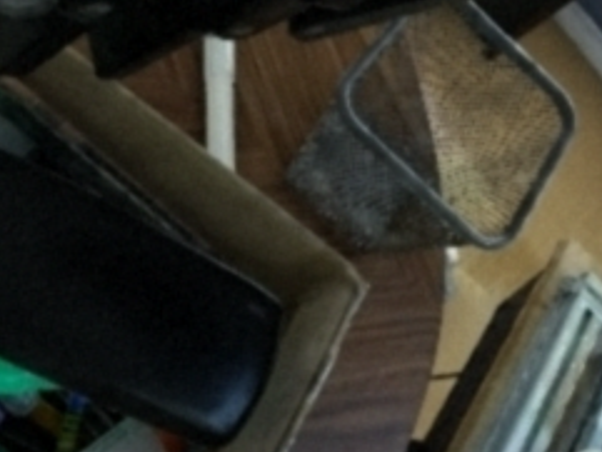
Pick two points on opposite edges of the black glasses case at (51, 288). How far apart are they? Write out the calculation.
True size ≈ 6.2 cm
Opposite edges: (14, 364), (99, 194)
Apparent size = √((99 − 14)² + (364 − 194)²) = 190 px
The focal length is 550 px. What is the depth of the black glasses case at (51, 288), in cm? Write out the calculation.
Depth = focal length × true size / apparent size = 550 × 6.2 / 190 = 17.9 cm
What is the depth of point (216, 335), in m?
0.195
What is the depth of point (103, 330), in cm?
18.4
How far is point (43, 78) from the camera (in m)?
0.215
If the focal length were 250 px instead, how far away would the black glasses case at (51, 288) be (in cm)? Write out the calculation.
Depth = focal length × true size / apparent size = 250 × 6.2 / 190 = 8.2 cm
